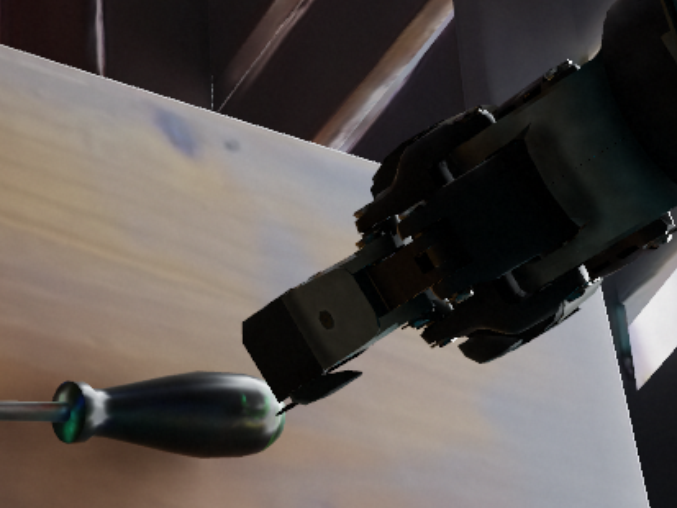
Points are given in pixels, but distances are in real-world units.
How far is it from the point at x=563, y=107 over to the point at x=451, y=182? 3.1 cm
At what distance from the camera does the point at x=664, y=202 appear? 62.9 cm
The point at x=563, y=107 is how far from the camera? 62.7 cm
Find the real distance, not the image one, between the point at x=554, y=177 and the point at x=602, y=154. 1.2 cm
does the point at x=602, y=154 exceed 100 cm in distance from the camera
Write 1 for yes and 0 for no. 0
